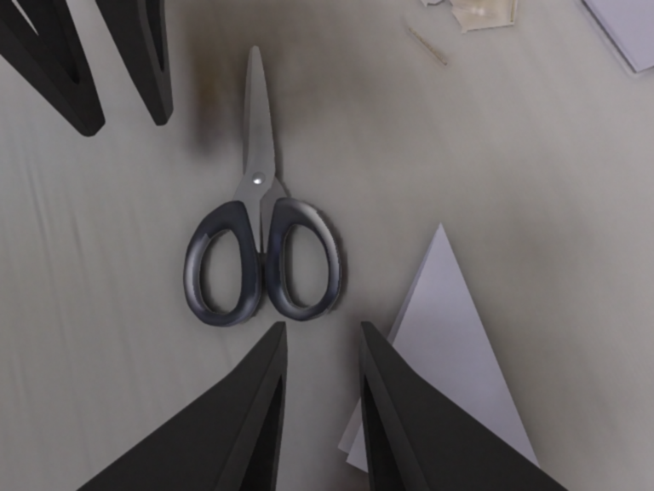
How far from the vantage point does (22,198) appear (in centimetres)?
17.2

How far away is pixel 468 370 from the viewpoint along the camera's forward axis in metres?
0.152

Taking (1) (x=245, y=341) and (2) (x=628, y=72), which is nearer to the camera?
(1) (x=245, y=341)

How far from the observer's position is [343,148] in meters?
0.179

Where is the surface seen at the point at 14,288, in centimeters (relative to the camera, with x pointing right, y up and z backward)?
(-13.0, -1.8, -16.4)

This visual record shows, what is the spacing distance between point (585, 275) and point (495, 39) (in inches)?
4.70

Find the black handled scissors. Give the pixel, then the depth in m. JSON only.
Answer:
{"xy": [250, 192], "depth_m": 0.167}

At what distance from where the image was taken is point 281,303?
155 millimetres

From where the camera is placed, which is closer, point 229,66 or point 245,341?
point 245,341

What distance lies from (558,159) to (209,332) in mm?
172

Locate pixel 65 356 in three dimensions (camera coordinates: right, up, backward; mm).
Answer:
(-105, -45, -158)

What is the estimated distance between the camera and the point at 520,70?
18.9 centimetres

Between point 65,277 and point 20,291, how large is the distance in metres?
0.019

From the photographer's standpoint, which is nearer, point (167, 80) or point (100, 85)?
point (167, 80)

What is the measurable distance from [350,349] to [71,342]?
4.44 inches

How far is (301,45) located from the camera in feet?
0.624

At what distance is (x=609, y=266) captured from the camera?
0.556 feet

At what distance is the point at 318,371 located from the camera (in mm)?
159
